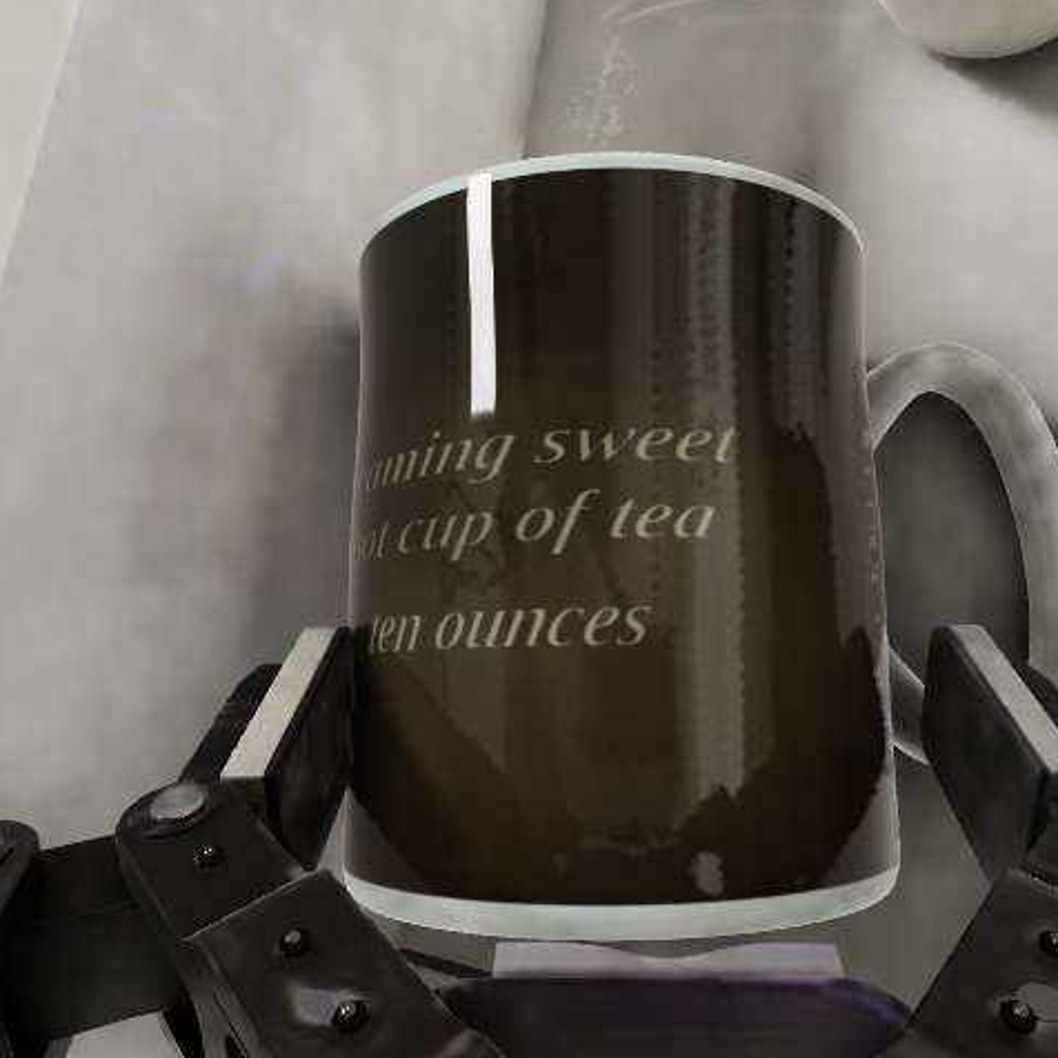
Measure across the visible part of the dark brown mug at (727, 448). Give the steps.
Real size: about 9.9 cm
Endpoints: (716, 935), (735, 164)
Apparent size = sqrt((735 - 716)^2 + (935 - 164)^2) = 771 px
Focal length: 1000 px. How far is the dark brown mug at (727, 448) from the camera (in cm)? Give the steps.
Distance from the camera = focal length * real size / apparent size = 1000 * 9.9 / 771 = 12.8 cm
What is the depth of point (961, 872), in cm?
17.6
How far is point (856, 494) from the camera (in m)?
0.145
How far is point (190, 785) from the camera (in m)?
0.105
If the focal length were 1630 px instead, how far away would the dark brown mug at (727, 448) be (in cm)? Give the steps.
Distance from the camera = focal length * real size / apparent size = 1630 * 9.9 / 771 = 20.9 cm
